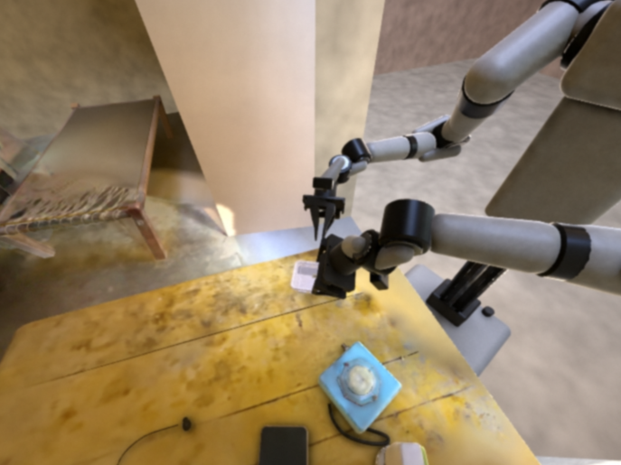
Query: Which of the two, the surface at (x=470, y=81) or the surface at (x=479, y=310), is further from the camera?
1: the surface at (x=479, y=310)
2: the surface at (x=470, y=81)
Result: 1
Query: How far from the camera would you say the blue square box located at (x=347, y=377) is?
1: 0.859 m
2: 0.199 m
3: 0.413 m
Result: 3
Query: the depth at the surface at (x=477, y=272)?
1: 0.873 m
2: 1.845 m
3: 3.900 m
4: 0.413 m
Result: 1
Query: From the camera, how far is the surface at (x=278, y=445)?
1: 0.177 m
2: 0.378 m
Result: 2
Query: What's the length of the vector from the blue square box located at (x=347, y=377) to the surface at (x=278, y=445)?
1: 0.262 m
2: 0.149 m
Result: 2
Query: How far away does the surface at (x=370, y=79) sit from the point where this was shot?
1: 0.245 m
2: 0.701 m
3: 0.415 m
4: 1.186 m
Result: 4
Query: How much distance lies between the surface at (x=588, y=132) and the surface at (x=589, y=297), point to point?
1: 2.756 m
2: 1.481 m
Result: 2
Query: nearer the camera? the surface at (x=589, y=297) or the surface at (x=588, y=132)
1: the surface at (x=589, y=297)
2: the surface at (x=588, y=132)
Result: 2
